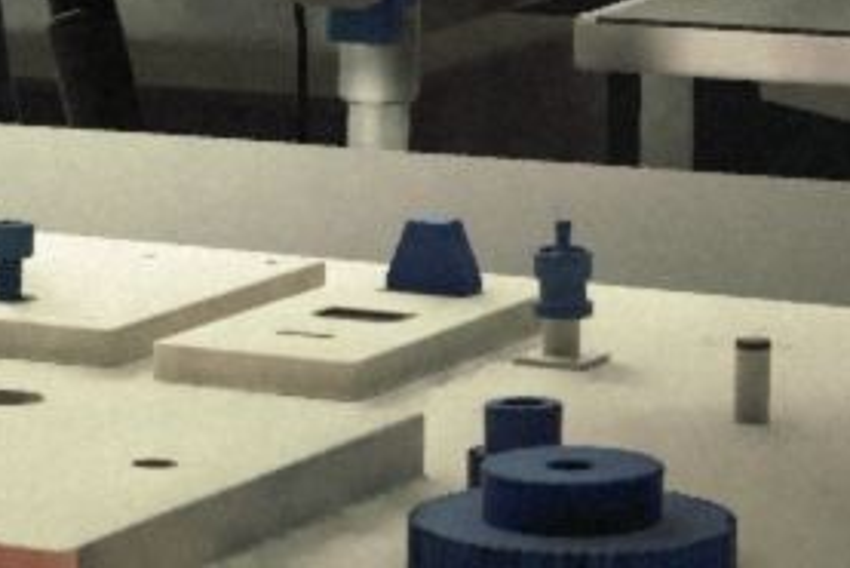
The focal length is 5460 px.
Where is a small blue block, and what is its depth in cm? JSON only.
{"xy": [440, 244], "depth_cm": 127.5}
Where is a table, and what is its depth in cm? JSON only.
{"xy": [820, 4], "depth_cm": 271.6}
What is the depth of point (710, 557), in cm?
100.9
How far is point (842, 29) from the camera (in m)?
2.618
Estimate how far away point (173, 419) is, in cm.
110.2
